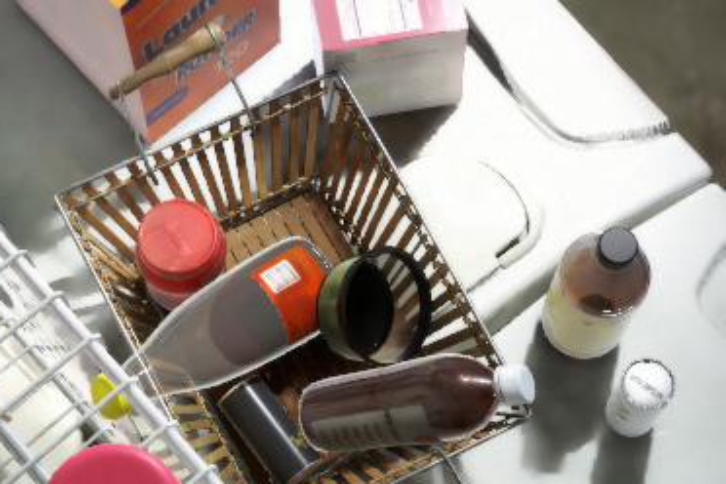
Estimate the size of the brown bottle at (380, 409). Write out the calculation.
Actual size ≈ 16.5 cm
Edge pixels: (300, 426), (499, 386)
Size in the image = √((499 − 300)² + (426 − 386)²) = 203 px
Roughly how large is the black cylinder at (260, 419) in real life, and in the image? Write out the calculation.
Actual size ≈ 9.0 cm
Edge pixels: (236, 386), (304, 477)
Size in the image = √((304 − 236)² + (477 − 386)²) = 114 px
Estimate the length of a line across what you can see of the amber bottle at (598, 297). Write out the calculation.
Actual size ≈ 6.8 cm
Edge pixels: (552, 279), (635, 312)
Size in the image = √((635 − 552)² + (312 − 279)²) = 89 px
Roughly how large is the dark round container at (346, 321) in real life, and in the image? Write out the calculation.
Actual size ≈ 9.1 cm
Edge pixels: (373, 248), (373, 364)
Size in the image = 364 − 248 = 116 px
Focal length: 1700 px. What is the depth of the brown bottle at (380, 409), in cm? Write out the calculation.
Distance from the camera = focal length × actual size / size in the image = 1700 × 16.5 / 203 = 138.2 cm
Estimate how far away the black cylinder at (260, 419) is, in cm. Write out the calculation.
Distance from the camera = focal length × actual size / size in the image = 1700 × 9.0 / 114 = 134.2 cm
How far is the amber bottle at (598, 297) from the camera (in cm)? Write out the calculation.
Distance from the camera = focal length × actual size / size in the image = 1700 × 6.8 / 89 = 129.9 cm
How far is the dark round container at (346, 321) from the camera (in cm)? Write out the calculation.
Distance from the camera = focal length × actual size / size in the image = 1700 × 9.1 / 116 = 133.4 cm
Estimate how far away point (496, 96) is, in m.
1.498
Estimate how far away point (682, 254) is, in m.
1.469
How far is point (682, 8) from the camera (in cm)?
252.7
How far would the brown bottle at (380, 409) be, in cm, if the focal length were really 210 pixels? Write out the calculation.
Distance from the camera = focal length × actual size / size in the image = 210 × 16.5 / 203 = 17.1 cm
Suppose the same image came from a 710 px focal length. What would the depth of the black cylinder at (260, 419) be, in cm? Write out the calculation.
Distance from the camera = focal length × actual size / size in the image = 710 × 9.0 / 114 = 56.1 cm
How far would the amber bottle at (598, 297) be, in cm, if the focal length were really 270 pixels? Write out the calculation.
Distance from the camera = focal length × actual size / size in the image = 270 × 6.8 / 89 = 20.6 cm
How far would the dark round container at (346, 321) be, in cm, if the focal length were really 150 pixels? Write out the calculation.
Distance from the camera = focal length × actual size / size in the image = 150 × 9.1 / 116 = 11.8 cm
